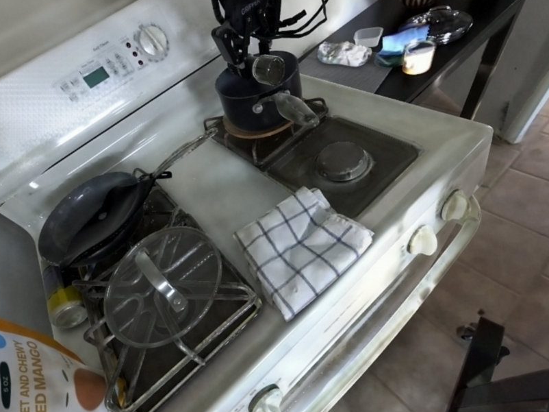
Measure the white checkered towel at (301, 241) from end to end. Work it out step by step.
Physical span ~ 15.5 cm
Edge pixels: (256, 280), (336, 212)
Span in pixels = sqrt((336 - 256)**2 + (280 - 212)**2) = 105 px
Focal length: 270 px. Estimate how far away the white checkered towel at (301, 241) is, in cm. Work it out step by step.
Depth = focal length * physical span / span in pixels = 270 * 15.5 / 105 = 39.9 cm
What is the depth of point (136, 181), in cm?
51.9
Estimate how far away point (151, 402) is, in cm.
35.4
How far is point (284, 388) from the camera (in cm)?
39.8
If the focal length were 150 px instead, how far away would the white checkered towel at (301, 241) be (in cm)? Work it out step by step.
Depth = focal length * physical span / span in pixels = 150 * 15.5 / 105 = 22.1 cm
